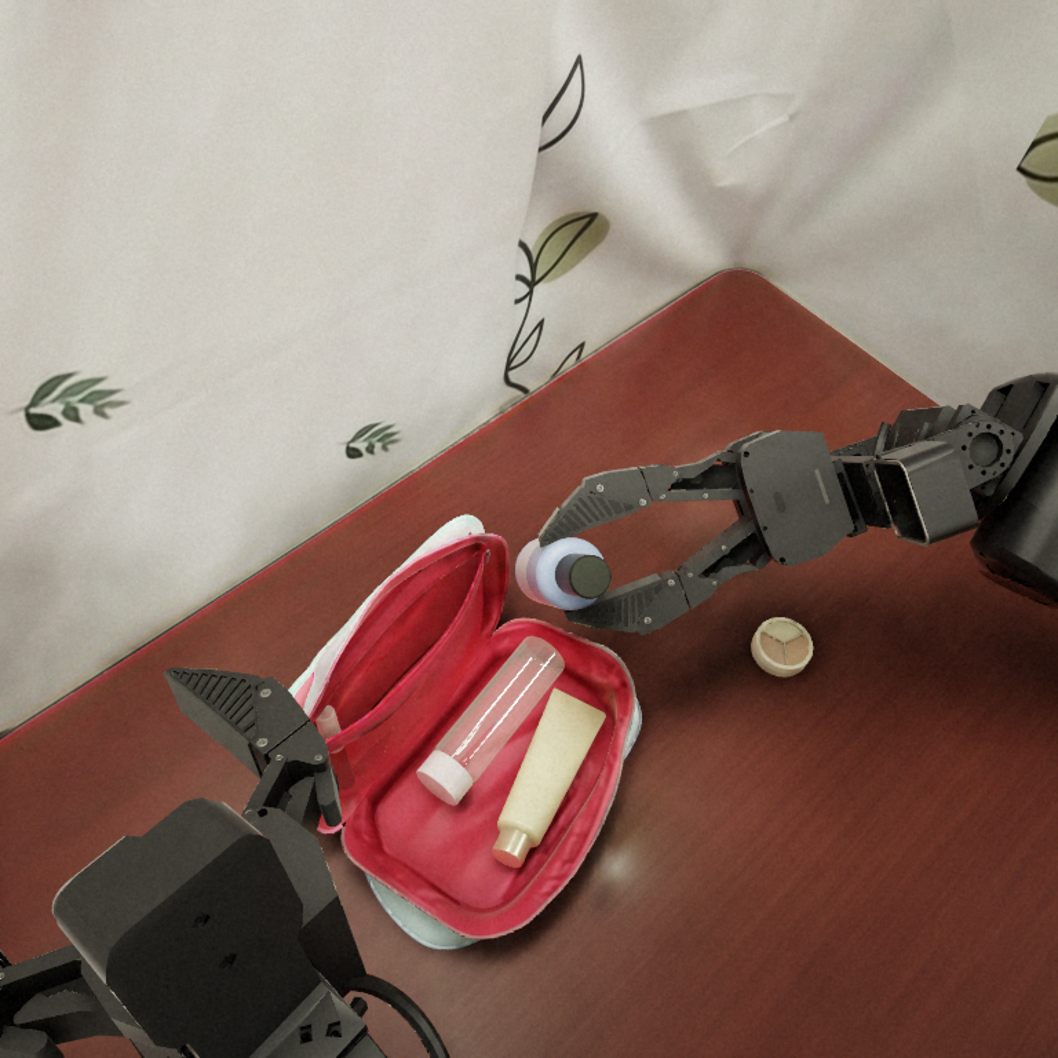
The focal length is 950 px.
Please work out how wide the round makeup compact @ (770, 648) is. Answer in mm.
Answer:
approx. 45 millimetres
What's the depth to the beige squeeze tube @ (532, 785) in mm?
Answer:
approx. 641 millimetres
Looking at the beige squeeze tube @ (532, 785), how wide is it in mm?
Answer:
approx. 36 millimetres
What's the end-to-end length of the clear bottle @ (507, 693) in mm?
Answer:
approx. 108 millimetres
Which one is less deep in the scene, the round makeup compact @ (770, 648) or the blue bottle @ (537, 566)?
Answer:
the blue bottle
